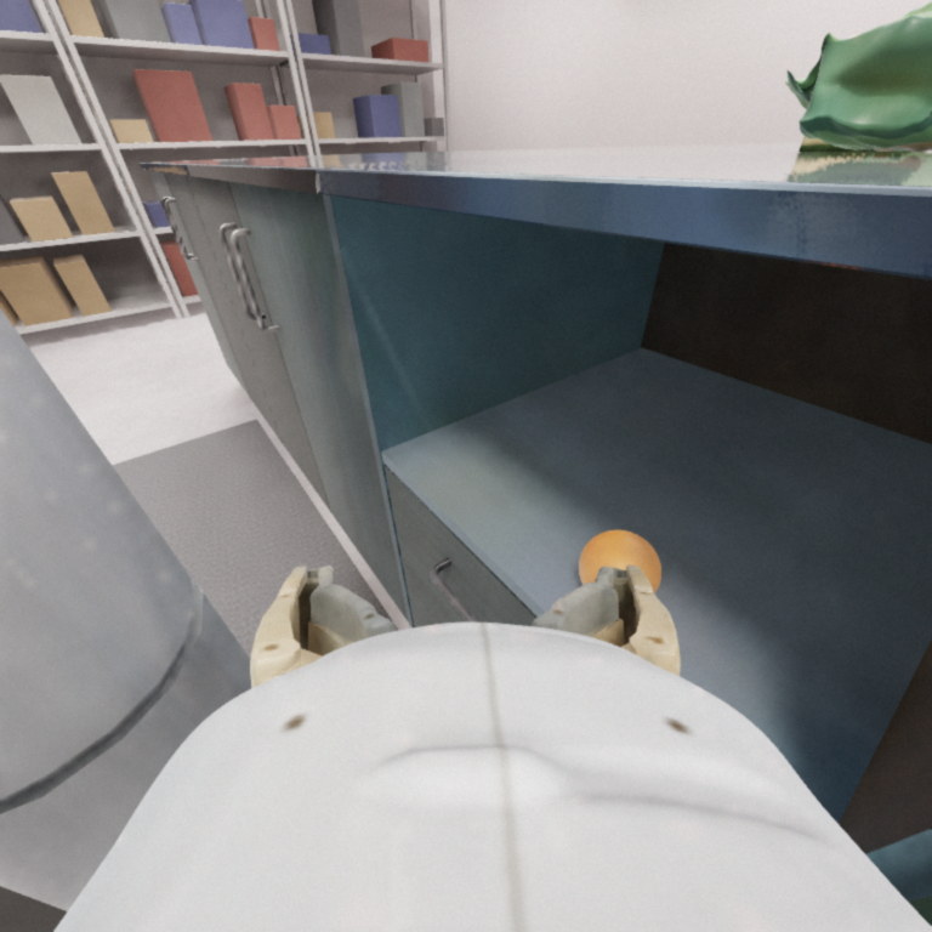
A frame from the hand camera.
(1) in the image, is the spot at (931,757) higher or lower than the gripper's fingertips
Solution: Lower
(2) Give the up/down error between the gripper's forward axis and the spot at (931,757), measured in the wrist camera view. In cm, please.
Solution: down 9.5
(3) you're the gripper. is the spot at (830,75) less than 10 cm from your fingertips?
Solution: No
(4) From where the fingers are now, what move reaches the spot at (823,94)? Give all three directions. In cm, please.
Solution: right 19.7, then up 25.7, then forward 7.3
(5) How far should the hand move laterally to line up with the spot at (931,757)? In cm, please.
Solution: right 23.4
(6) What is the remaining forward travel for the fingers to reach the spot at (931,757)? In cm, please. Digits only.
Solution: 1.7
